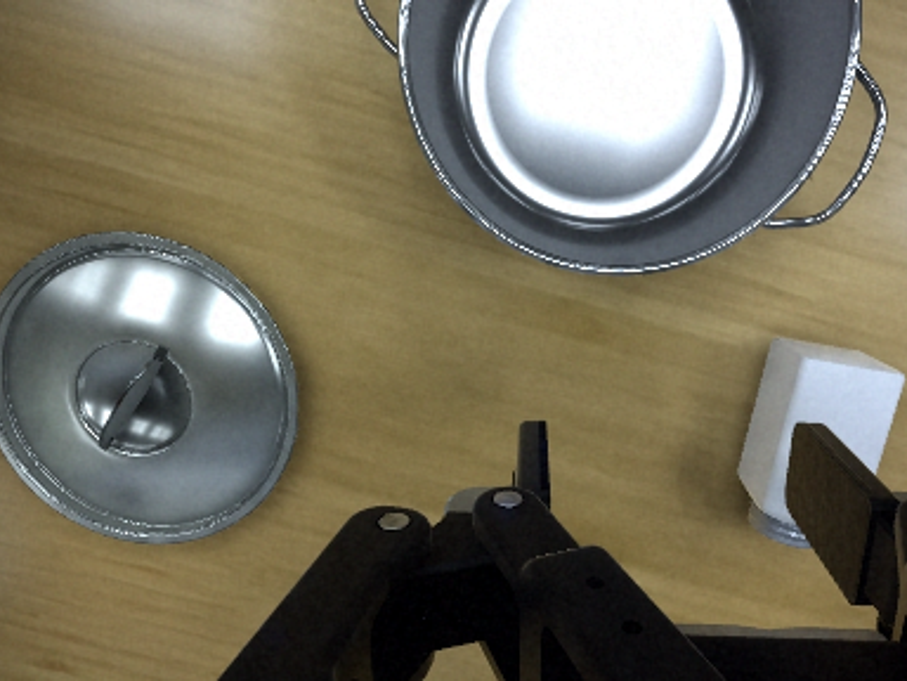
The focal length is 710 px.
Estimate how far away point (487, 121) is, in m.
0.244
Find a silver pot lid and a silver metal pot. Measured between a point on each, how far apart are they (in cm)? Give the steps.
Silver pot lid: at (175, 348), depth ~ 25.8 cm
Silver metal pot: at (608, 112), depth ~ 24.1 cm
Gap in the image plane ~ 17.5 cm
Depth gap = 25.8 - 24.1 = 1.7 cm
Total distance = sqrt(gap in the image plane**2 + depth gap**2) = sqrt(17.5**2 + 1.7**2) = 17.6 cm
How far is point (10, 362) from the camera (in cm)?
27.0
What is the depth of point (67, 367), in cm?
26.2
